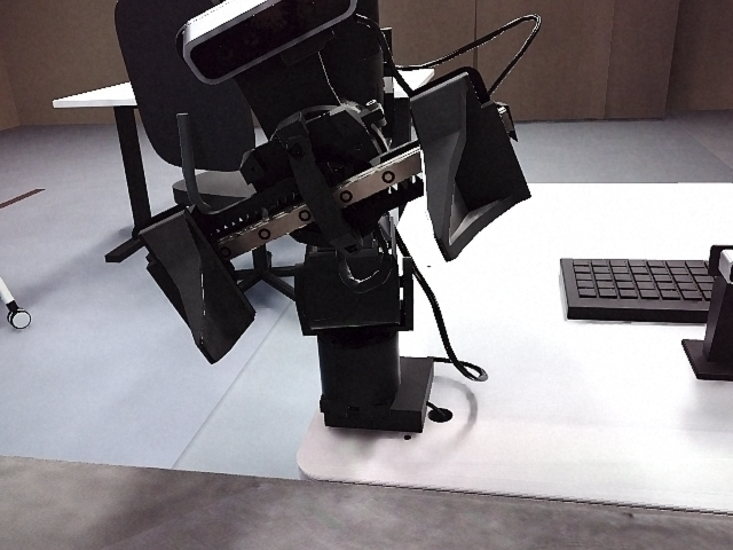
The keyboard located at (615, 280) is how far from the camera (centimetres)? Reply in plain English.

The keyboard located at (615, 280) sits 71.4 centimetres from the camera.

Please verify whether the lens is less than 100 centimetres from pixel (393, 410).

Yes.

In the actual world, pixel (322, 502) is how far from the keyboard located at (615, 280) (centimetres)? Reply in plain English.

As the crow flies, pixel (322, 502) to the keyboard located at (615, 280) is 40.0 centimetres.

